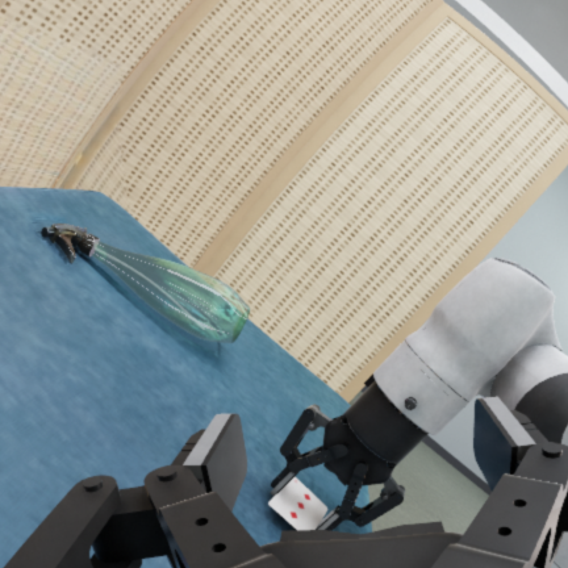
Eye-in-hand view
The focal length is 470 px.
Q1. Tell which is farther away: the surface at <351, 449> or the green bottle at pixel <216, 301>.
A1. the green bottle at pixel <216, 301>

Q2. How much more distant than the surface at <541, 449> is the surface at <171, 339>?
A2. approx. 538mm

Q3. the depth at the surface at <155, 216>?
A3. approx. 1291mm

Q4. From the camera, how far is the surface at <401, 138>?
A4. approx. 1284mm

